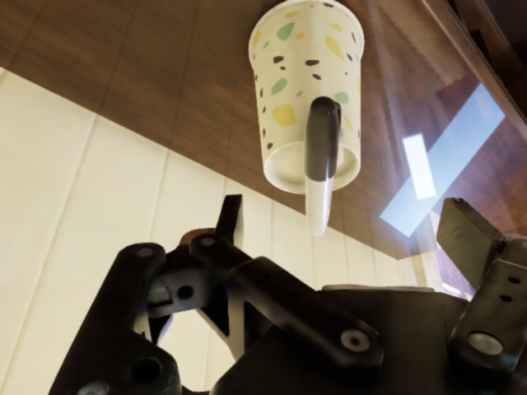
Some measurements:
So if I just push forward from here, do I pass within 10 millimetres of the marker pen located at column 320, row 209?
no
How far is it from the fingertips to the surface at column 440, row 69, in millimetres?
194
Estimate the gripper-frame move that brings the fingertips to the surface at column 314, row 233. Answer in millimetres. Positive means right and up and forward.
(1, -62, 80)
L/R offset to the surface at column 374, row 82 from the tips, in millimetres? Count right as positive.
54
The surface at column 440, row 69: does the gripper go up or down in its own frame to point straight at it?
up
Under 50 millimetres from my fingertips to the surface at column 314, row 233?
no
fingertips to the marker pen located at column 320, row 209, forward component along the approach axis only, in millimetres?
54
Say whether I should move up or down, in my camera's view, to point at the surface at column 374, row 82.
up
